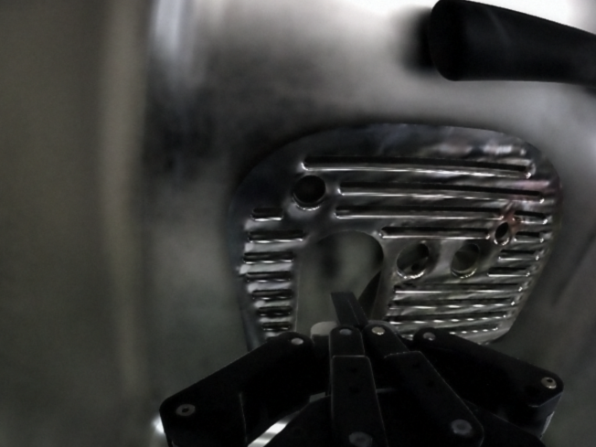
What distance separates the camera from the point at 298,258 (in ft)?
0.516

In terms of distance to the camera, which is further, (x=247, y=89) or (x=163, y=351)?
(x=163, y=351)

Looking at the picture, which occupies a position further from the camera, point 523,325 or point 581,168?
point 523,325

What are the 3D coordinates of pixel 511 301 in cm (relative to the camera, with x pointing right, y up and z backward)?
(13.1, -4.3, -18.8)

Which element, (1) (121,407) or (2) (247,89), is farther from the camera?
(1) (121,407)

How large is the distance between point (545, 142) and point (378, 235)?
10.0cm

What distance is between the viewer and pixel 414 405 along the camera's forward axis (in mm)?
82

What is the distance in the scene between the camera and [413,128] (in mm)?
133

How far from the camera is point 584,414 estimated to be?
0.201m

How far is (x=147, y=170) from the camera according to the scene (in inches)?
5.08

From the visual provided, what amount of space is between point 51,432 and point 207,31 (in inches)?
5.94

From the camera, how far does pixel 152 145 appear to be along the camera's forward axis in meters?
0.126

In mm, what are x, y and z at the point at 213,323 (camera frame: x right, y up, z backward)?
(-45, -53, -183)

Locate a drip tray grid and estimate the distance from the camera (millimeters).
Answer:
(469, 142), 138 millimeters

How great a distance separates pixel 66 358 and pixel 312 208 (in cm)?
10.9

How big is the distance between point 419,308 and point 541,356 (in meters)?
0.146

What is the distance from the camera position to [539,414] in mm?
79

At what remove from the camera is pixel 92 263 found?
11.2 cm
